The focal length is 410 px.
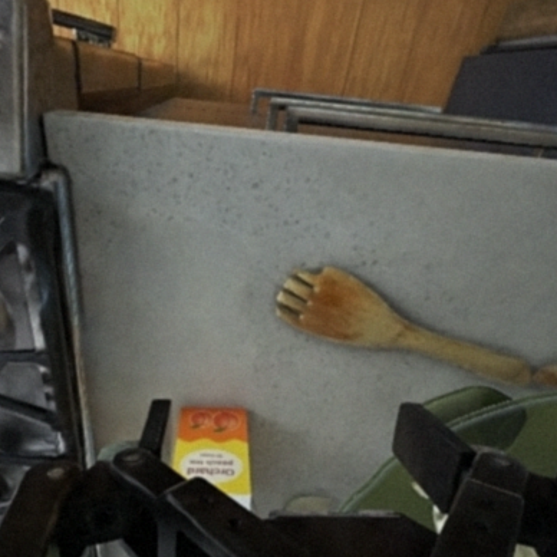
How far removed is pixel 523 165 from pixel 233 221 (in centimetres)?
20.2

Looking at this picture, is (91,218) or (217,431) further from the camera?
(217,431)

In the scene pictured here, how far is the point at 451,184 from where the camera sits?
13.34 inches

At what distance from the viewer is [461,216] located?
0.349m

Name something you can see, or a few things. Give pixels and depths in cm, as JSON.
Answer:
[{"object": "stovetop", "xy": [25, 210], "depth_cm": 25.7}, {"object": "wooden utensil", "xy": [361, 315], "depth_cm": 36.0}, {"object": "drawer", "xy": [333, 118], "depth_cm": 38.1}]

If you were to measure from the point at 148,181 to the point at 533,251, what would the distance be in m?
0.297

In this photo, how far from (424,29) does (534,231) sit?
0.953 meters

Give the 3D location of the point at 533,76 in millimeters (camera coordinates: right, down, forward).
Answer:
(427, -329, 931)

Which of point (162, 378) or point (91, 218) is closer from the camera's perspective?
point (91, 218)

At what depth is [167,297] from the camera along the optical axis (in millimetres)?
341

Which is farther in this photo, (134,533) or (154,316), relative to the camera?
(154,316)

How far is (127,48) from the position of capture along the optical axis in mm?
1068

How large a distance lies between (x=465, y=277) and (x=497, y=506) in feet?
0.984

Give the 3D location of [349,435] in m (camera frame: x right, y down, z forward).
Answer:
(0.068, 0.173, 0.428)

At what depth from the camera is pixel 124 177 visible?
30.2 centimetres

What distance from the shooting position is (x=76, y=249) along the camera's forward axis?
315 millimetres

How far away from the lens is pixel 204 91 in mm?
1128

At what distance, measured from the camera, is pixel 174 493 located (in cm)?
7.8
